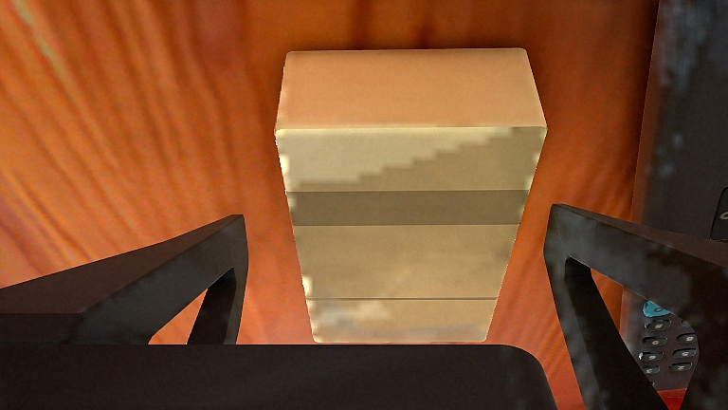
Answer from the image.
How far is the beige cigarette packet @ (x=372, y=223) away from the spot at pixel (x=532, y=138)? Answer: Approximately 4.0 cm.
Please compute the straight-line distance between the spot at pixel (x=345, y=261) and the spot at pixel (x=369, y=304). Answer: Approximately 2.1 cm.
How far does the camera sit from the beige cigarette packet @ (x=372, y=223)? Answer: Approximately 13.2 cm.
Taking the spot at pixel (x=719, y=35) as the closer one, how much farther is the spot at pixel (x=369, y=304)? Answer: Approximately 5.5 cm.
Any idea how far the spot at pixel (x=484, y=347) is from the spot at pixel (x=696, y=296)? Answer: Approximately 3.9 cm.
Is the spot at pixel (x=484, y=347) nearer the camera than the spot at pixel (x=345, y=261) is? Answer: Yep.
